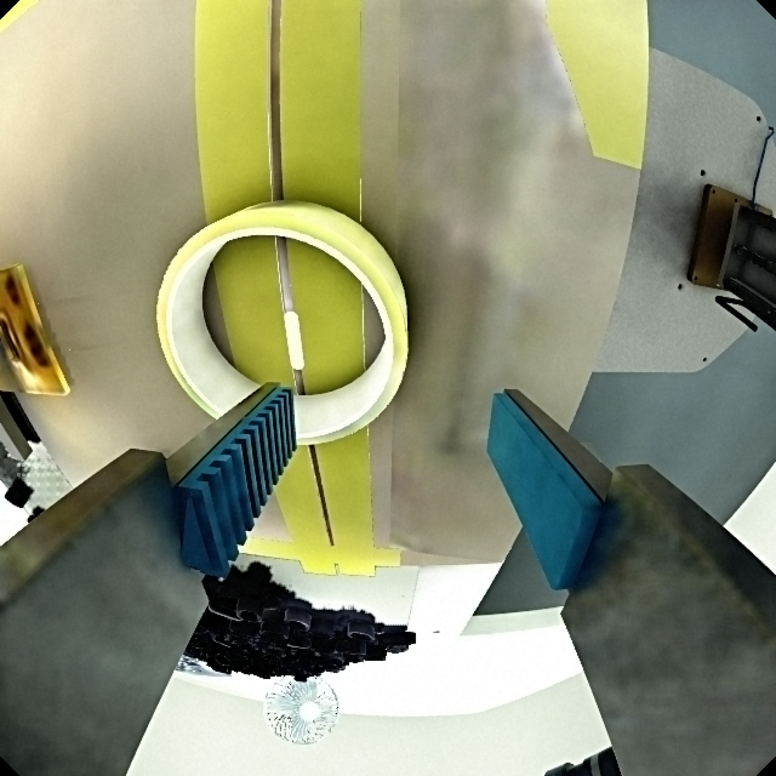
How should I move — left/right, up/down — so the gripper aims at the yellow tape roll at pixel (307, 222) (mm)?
left by 23 millimeters, up by 49 millimeters
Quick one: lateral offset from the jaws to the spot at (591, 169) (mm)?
right by 67 millimeters
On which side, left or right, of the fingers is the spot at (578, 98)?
right
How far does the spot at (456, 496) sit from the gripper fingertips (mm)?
122 millimeters
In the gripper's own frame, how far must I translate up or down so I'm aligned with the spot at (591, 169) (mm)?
up by 76 millimeters
